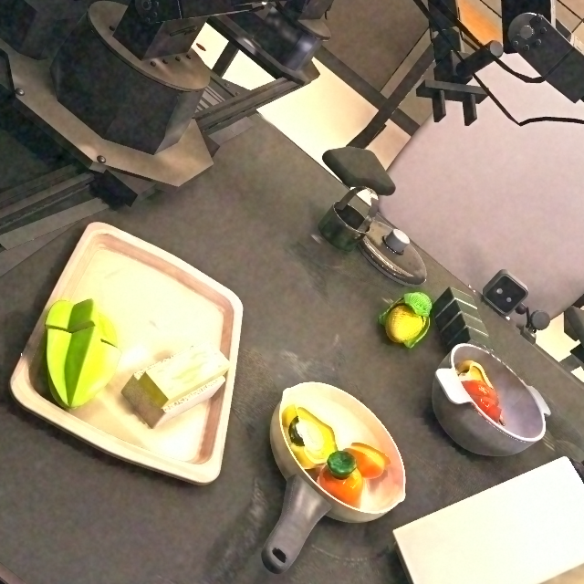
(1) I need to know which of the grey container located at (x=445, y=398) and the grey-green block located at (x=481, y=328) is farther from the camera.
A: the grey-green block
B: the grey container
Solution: A
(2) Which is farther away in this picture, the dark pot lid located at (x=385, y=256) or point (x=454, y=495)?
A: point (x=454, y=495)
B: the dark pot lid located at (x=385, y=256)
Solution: B
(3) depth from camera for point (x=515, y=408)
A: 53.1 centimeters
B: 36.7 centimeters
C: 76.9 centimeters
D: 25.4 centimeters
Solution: C
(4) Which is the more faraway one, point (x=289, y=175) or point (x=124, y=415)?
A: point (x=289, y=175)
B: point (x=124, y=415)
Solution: A
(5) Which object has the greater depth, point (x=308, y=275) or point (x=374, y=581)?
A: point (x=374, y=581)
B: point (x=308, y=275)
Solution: B
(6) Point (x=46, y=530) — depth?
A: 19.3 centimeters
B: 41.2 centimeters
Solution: B
